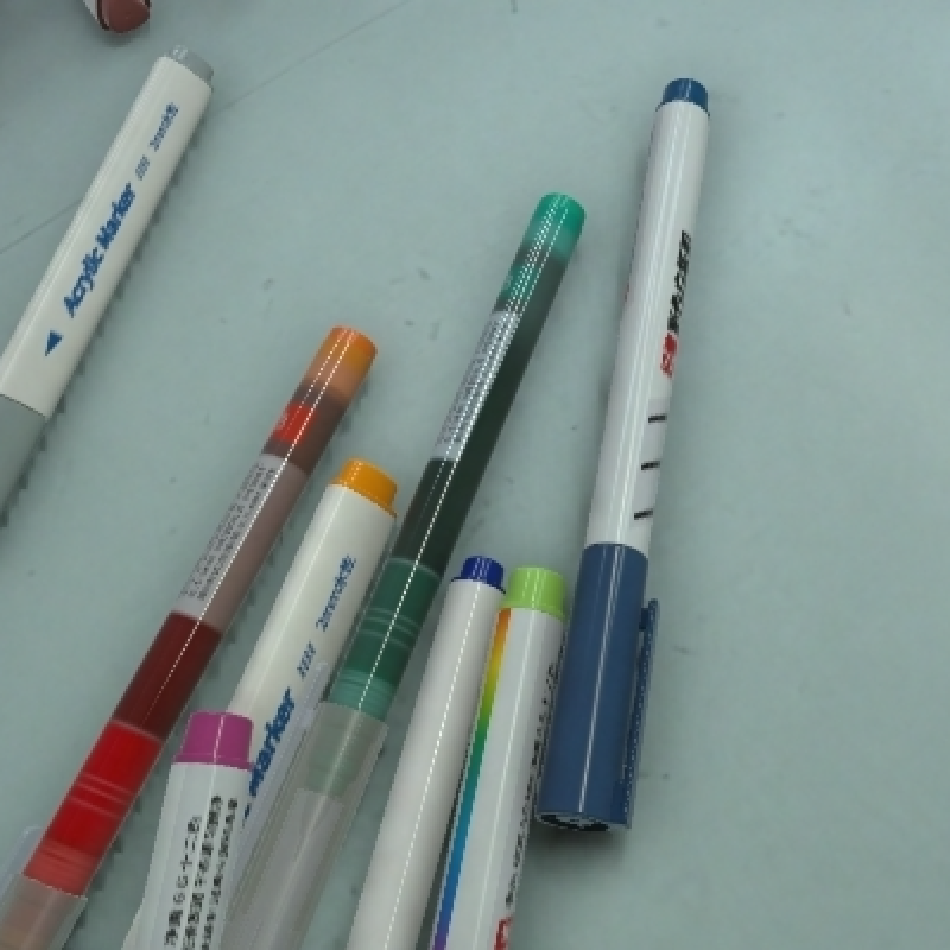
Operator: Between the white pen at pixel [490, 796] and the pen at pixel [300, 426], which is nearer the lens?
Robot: The white pen
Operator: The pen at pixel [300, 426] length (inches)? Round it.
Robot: 4 inches
